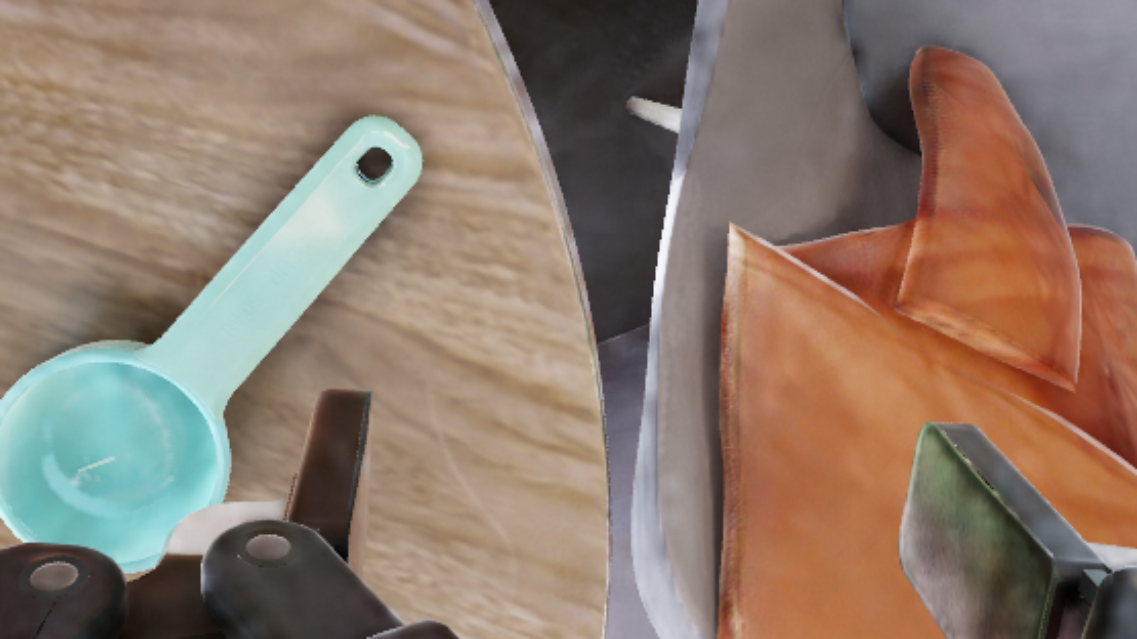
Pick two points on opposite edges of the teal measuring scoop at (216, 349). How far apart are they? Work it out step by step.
Actual size ≈ 14.6 cm
Endpoints: (18, 536), (421, 157)
Size in the image = √((421 − 18)² + (536 − 157)²) = 553 px
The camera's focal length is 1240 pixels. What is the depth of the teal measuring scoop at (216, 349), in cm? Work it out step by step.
Distance = focal length × actual size ÷ size in the image = 1240 × 14.6 ÷ 553 = 32.7 cm
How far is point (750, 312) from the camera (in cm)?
77.1
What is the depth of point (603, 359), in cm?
140.5
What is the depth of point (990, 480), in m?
0.144
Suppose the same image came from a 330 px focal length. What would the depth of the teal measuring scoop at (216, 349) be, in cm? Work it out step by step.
Distance = focal length × actual size ÷ size in the image = 330 × 14.6 ÷ 553 = 8.7 cm
